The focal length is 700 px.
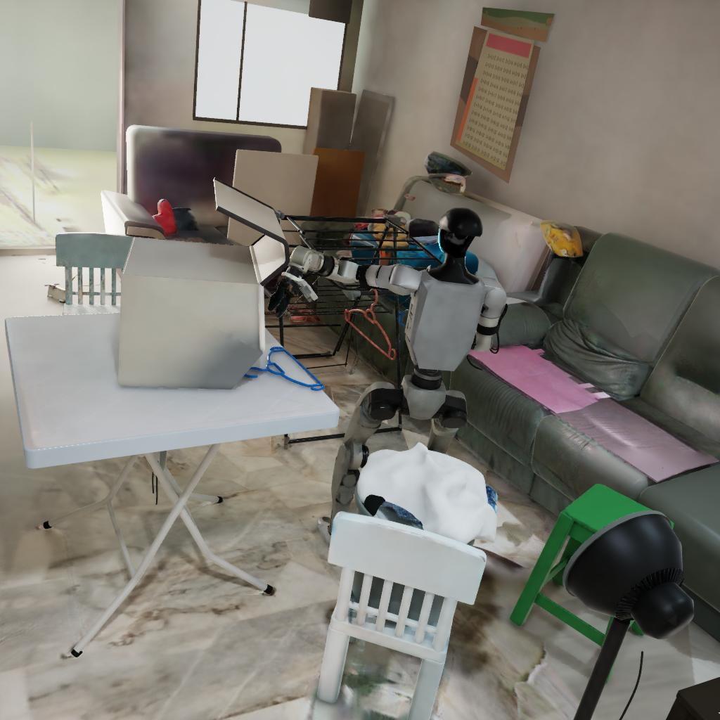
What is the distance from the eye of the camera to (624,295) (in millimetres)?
3161

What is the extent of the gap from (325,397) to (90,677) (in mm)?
977

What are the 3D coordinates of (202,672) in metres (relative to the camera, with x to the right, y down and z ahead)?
(-0.438, 0.868, 1.937)

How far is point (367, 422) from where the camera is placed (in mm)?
2287

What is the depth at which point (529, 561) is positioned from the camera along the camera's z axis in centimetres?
258.9

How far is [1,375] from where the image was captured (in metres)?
3.248

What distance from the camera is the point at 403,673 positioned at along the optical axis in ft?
6.684

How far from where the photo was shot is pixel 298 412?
1836 mm

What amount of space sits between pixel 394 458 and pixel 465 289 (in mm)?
546

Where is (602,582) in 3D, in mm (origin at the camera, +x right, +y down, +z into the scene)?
(500, 458, 1435)

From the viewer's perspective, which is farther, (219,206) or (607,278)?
(607,278)

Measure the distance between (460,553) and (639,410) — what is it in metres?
1.637

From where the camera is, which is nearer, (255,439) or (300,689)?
(300,689)

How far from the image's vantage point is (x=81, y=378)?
1843 mm

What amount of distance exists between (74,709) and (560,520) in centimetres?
144.0

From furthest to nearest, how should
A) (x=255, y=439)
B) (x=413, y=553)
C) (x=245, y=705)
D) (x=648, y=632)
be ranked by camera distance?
(x=255, y=439) → (x=245, y=705) → (x=413, y=553) → (x=648, y=632)

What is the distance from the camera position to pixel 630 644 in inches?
89.74
